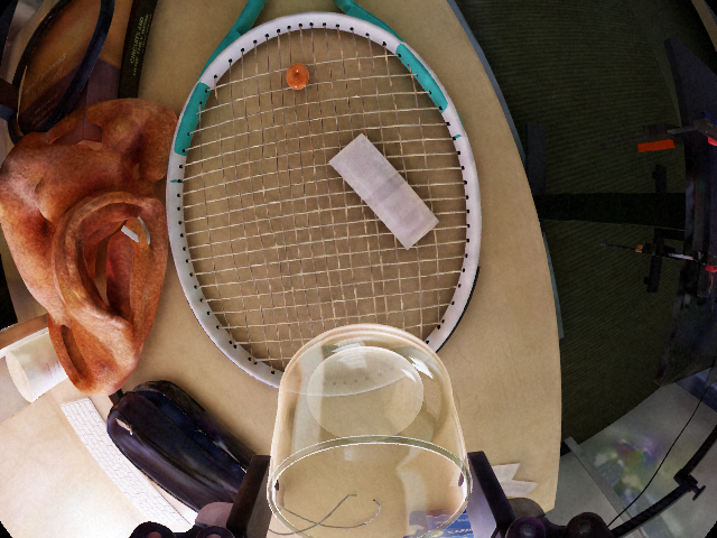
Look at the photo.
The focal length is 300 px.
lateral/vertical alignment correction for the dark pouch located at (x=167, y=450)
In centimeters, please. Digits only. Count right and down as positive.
(-22.1, 14.9)
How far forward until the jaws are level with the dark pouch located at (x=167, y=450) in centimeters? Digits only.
12.0
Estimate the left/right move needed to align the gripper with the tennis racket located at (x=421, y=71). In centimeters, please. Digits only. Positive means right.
4.7
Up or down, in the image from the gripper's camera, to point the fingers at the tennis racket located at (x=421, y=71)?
up
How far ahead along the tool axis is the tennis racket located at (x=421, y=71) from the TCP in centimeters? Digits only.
13.6
